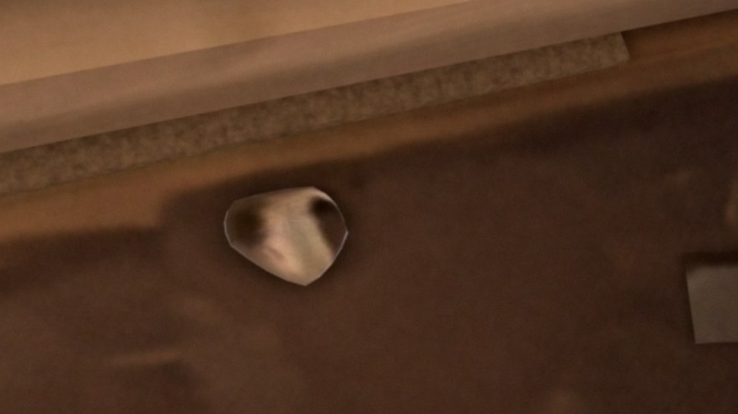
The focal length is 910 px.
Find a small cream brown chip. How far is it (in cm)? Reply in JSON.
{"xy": [302, 254], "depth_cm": 23.5}
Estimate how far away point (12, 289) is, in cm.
23.8
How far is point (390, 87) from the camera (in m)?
0.27
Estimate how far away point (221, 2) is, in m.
0.18
